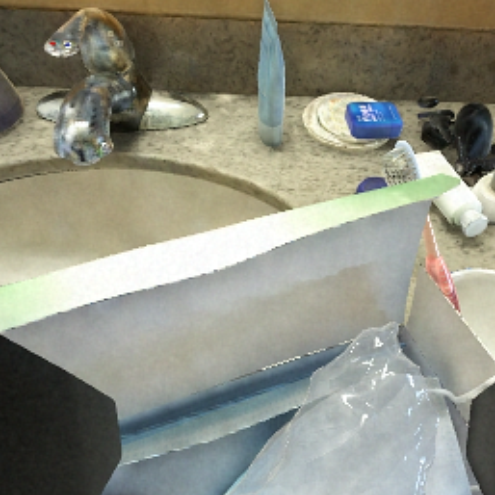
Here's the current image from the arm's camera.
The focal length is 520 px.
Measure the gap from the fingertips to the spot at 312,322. around 13.9 cm
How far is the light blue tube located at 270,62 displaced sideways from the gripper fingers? 3.3 cm left
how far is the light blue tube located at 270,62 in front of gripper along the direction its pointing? around 39.5 cm
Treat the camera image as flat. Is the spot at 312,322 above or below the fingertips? above
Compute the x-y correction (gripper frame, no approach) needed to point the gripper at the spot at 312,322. 0.3 cm right, 3.4 cm down
